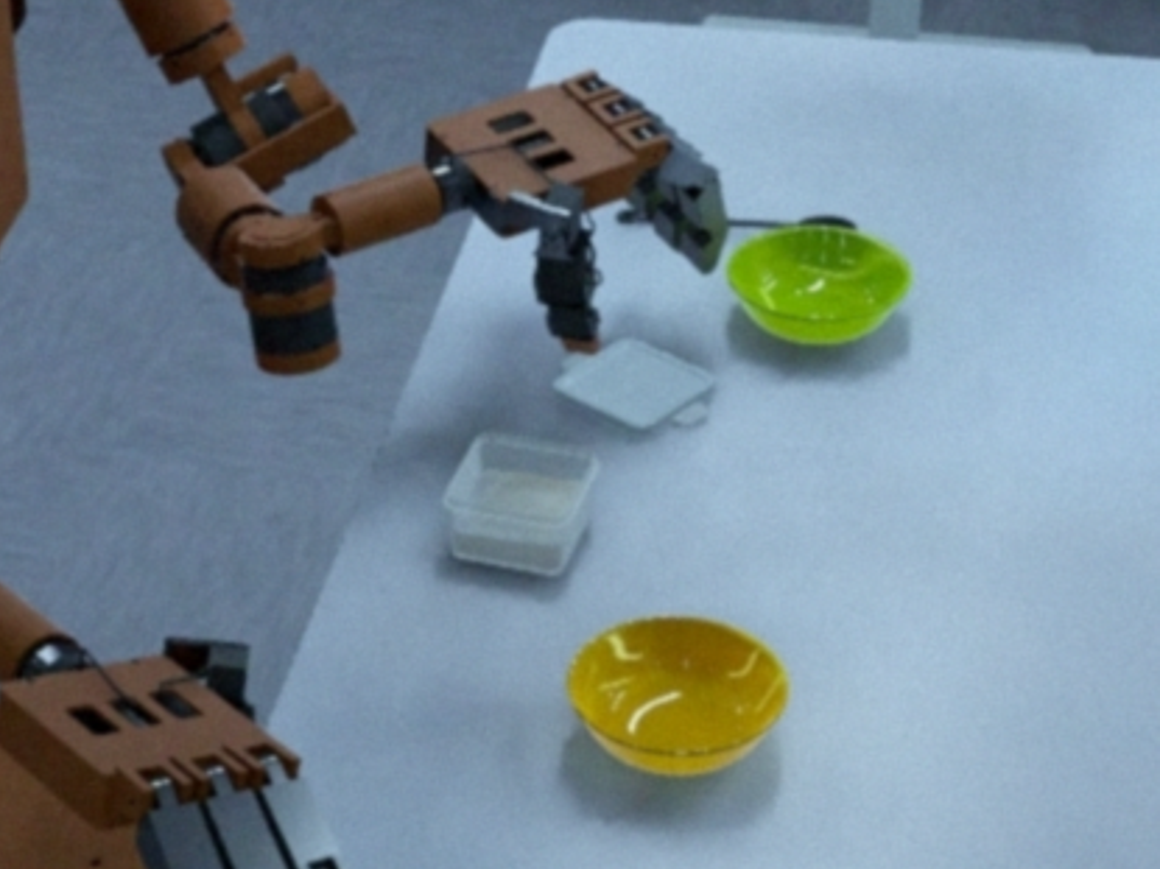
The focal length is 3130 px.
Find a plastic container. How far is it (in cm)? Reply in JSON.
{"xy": [493, 526], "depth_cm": 232.0}
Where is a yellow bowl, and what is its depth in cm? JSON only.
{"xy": [666, 672], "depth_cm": 220.7}
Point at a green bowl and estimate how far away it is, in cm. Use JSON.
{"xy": [820, 305], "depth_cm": 262.0}
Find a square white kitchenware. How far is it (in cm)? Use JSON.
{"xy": [596, 389], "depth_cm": 252.1}
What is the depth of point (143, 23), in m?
2.578
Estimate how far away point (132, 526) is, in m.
3.732
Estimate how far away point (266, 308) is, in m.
2.337
